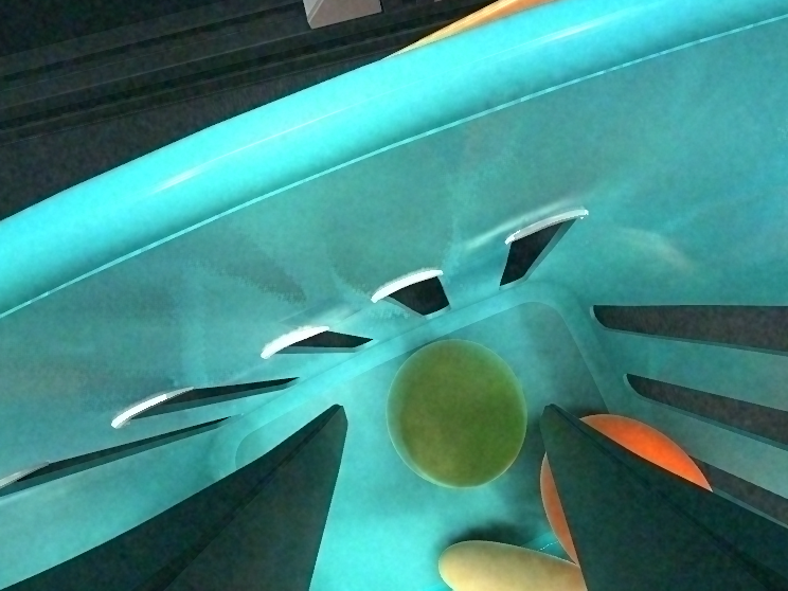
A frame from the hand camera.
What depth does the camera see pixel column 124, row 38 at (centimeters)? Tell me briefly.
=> The depth is 13.6 cm.
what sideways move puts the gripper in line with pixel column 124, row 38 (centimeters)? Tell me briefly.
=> Looks like 12.2 cm to the left.
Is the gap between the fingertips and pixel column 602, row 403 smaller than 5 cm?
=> nope
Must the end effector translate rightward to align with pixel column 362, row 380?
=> nope
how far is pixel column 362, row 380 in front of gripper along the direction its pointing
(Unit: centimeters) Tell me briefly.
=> 3.2 cm more.
